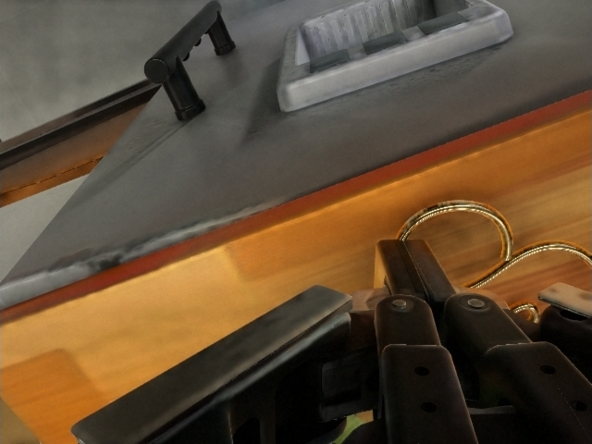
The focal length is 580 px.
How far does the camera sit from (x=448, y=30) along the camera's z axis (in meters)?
0.26

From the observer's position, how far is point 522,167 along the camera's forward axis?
0.16 metres

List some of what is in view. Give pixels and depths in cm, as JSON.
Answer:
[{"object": "metal hook", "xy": [437, 209], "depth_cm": 15.7}]

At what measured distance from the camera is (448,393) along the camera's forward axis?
3.50 inches

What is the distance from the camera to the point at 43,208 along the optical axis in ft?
1.05

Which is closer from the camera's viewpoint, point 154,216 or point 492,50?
point 154,216

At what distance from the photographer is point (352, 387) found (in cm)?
11.9

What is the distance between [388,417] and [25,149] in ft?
1.82

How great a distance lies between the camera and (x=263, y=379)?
10.1 centimetres

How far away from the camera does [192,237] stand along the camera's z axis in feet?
0.64

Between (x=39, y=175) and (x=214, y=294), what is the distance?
12.33 inches

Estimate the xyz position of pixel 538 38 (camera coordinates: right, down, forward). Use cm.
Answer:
(10.1, -7.7, 24.2)

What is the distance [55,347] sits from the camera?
0.658 feet

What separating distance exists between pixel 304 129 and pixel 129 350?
11.1cm

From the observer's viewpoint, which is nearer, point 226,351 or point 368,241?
point 226,351

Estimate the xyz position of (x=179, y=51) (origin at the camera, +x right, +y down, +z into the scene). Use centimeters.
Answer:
(-6.5, -9.6, 32.7)

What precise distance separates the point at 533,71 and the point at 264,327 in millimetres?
158

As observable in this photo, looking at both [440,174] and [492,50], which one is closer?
[440,174]
